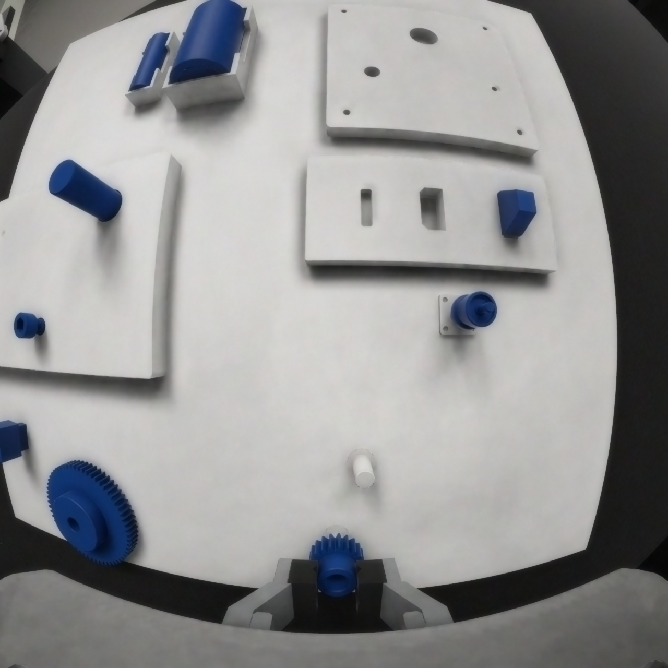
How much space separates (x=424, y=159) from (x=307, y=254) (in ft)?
0.226

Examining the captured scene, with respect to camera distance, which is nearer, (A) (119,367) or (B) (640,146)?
(A) (119,367)

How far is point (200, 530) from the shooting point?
0.139 meters

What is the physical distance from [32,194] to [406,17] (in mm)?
247

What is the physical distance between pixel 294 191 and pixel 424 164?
60mm

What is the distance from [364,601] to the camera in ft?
0.297

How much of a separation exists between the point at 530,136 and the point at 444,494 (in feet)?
0.604

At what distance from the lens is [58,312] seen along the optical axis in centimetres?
12.9

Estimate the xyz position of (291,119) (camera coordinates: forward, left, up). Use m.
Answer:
(0.144, 0.021, 0.106)

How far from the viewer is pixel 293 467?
0.458 feet

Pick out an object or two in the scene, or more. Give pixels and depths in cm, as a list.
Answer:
- blue thin cylinder (155,60): 13.2 cm
- blue thick cylinder (218,19): 11.4 cm
- blue toothed disc (95,522): 12.2 cm
- blue toothed cylinder (338,557): 10.9 cm
- blue small peg (514,222): 12.3 cm
- blue small fastener (31,324): 11.7 cm

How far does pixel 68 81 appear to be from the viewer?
0.147 m

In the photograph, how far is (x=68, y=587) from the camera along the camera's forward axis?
0.055 meters

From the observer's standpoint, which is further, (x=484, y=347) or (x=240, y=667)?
(x=484, y=347)

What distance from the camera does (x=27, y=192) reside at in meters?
0.131

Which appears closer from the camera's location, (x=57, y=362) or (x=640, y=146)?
(x=57, y=362)

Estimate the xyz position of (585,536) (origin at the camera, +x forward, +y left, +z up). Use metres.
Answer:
(0.137, -0.151, -0.121)

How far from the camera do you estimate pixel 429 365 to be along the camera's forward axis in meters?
0.140
